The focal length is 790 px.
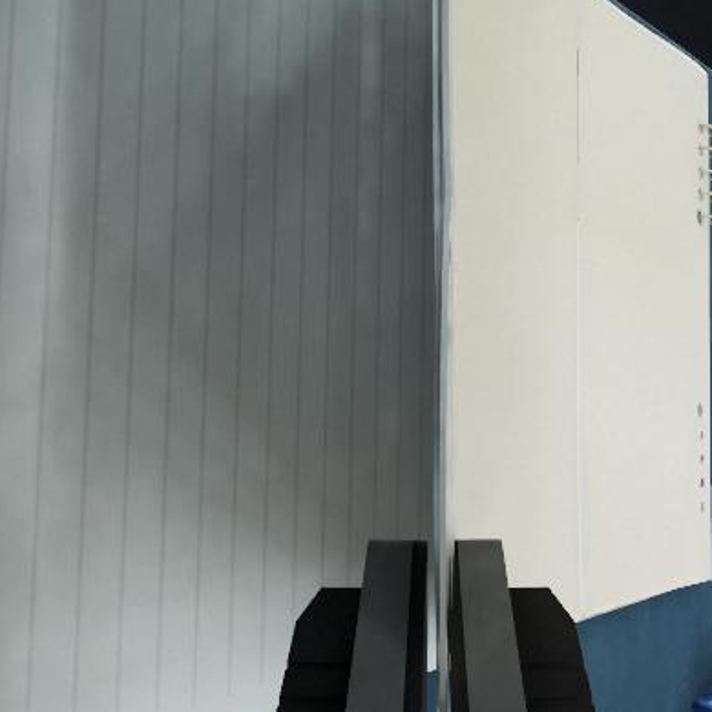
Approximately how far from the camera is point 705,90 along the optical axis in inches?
12.64

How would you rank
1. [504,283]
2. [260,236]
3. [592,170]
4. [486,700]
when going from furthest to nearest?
[592,170], [504,283], [260,236], [486,700]

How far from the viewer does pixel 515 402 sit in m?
0.202

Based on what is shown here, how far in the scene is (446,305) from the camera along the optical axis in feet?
0.240

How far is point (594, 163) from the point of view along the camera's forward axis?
0.262 meters

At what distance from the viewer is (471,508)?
175 mm

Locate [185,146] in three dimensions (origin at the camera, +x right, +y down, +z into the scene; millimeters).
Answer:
(-34, -43, 166)

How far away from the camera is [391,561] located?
85mm

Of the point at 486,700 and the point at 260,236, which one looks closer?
the point at 486,700

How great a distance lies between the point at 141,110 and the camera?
160mm

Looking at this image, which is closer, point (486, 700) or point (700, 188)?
point (486, 700)

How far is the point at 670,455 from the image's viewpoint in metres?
0.289

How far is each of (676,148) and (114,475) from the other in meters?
0.249

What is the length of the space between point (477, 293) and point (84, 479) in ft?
0.305

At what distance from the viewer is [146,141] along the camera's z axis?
161 mm

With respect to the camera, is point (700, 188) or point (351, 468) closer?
point (351, 468)

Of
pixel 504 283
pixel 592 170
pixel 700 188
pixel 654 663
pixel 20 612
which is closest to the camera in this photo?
pixel 20 612

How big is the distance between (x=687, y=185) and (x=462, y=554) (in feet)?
0.876

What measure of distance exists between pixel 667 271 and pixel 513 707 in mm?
257

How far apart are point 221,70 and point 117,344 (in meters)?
0.063

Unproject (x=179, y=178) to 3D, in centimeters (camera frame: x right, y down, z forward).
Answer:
(-3.5, -3.6, 16.5)

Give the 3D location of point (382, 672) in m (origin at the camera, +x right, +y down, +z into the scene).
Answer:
(0.003, 0.029, 0.072)

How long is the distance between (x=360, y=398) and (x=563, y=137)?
11.4 centimetres
